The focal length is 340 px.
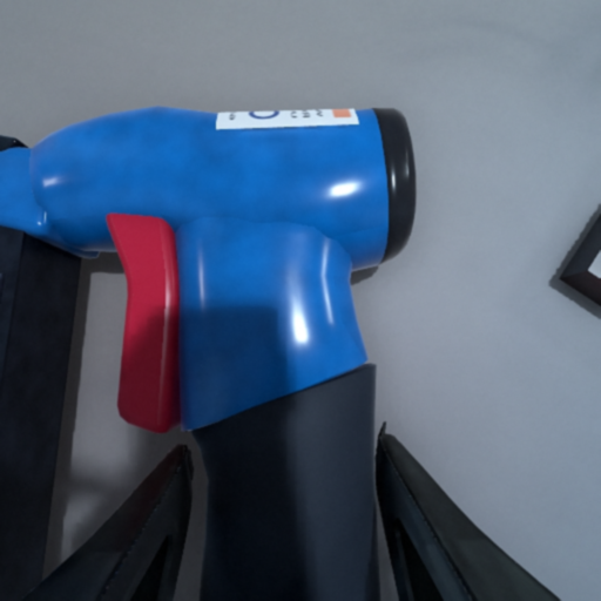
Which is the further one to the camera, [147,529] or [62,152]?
[62,152]

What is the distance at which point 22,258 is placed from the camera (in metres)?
0.090

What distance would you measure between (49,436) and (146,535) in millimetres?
57

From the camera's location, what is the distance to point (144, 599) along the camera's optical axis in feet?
0.241

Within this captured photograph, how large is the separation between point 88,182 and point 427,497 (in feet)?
0.349

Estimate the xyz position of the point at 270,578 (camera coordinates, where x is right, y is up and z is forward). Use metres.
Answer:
(-0.006, -0.055, 0.069)

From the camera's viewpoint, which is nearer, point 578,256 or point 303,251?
point 303,251

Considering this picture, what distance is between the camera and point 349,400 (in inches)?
3.07

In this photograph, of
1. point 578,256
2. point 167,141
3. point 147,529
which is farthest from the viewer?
point 578,256

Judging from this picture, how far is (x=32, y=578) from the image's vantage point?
94 mm

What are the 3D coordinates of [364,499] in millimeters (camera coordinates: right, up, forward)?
(14, -44, 76)

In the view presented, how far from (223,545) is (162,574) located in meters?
0.016

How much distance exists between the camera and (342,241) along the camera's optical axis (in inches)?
3.35

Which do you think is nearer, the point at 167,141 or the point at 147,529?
the point at 147,529

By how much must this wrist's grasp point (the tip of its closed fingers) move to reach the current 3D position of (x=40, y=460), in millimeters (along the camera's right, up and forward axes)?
(-69, -2, 1)

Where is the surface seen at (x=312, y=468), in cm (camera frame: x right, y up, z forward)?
(0.3, -3.5, 7.2)

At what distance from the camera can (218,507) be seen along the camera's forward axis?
7.6cm

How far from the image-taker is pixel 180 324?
86mm

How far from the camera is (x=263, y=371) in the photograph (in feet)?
0.251

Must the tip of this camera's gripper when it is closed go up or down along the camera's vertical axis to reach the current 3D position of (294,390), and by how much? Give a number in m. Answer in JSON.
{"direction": "up", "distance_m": 0.023}

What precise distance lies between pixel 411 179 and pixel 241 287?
0.048 m

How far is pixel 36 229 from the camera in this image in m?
0.090

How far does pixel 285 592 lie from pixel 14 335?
0.287ft

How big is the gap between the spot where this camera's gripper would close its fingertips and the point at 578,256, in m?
0.111

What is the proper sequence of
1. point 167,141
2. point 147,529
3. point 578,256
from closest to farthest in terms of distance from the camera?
point 147,529 < point 167,141 < point 578,256

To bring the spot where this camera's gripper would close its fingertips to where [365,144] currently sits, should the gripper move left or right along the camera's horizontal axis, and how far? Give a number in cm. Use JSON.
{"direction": "right", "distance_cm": 2.0}

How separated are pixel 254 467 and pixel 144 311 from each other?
0.146 ft
